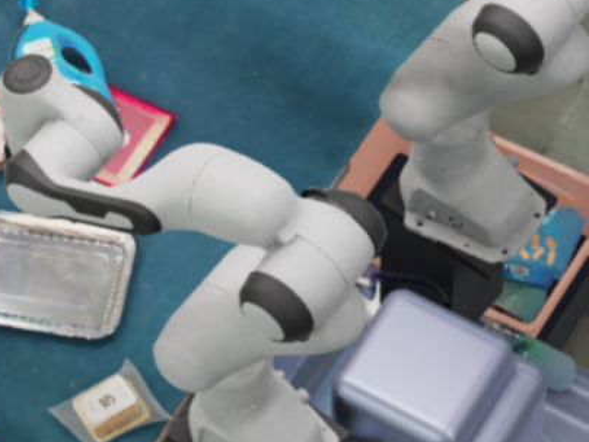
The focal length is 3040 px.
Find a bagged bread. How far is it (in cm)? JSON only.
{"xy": [83, 415], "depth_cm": 440.9}
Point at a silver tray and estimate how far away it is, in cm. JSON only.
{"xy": [28, 251], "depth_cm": 460.4}
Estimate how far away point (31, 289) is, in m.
4.569
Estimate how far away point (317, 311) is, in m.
3.778
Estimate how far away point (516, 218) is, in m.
4.497
